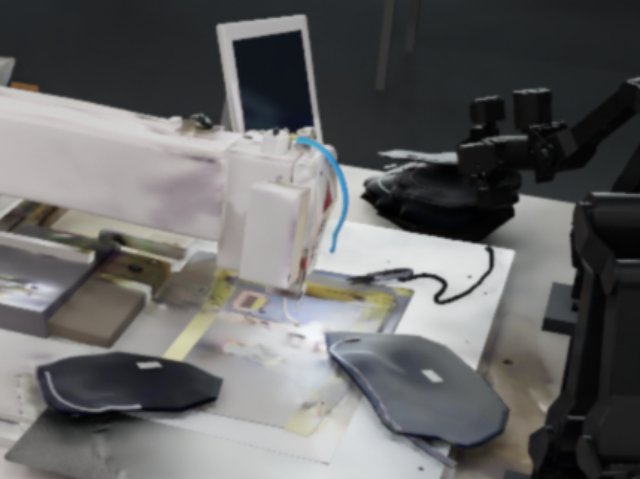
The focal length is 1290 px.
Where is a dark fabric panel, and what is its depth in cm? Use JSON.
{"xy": [67, 394], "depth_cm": 171.5}
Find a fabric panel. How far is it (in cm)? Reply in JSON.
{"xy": [382, 366], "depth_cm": 181.9}
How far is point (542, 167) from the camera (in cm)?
208.8
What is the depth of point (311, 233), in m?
1.77
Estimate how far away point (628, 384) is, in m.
1.35
